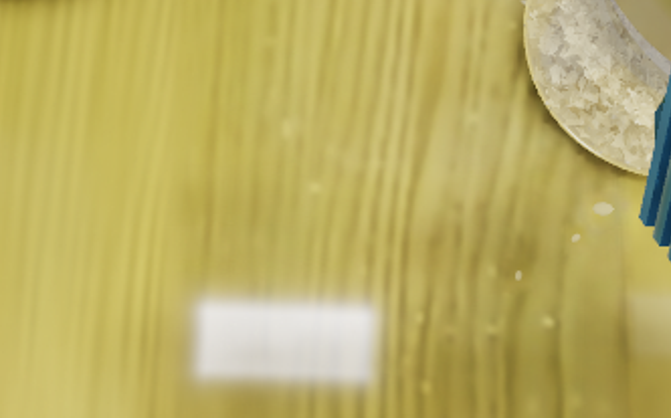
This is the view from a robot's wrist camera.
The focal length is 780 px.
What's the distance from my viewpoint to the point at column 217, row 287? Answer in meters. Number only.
0.230
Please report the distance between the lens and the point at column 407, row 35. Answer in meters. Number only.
0.238
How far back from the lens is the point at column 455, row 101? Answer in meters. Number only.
0.235
